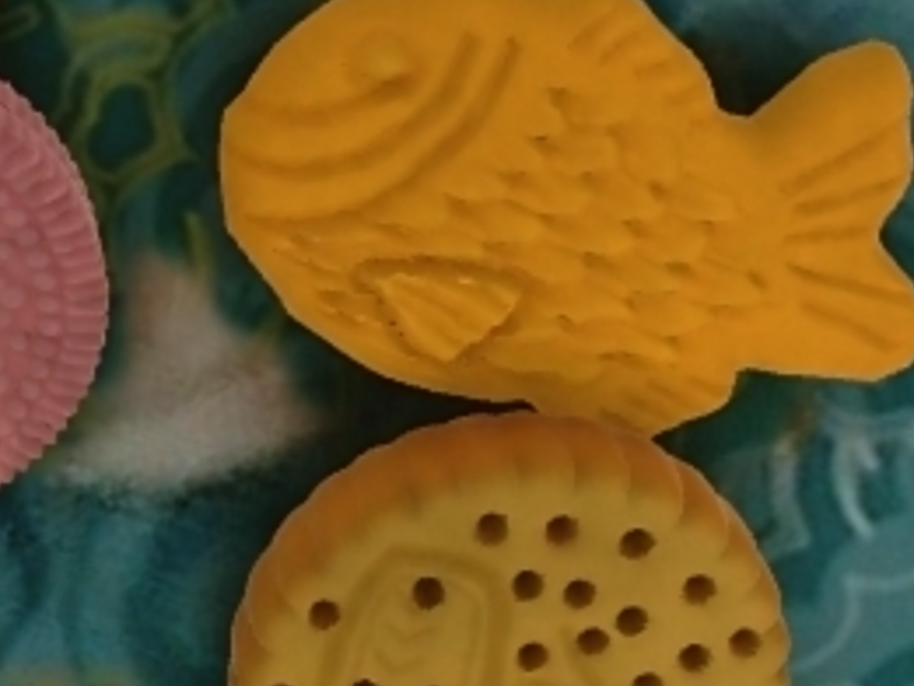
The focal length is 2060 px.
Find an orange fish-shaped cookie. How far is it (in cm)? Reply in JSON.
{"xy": [442, 124], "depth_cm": 15.7}
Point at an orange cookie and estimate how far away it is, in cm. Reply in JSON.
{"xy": [586, 607], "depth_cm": 17.0}
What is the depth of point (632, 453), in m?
0.17
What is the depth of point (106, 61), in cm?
16.7
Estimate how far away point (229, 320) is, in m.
0.18
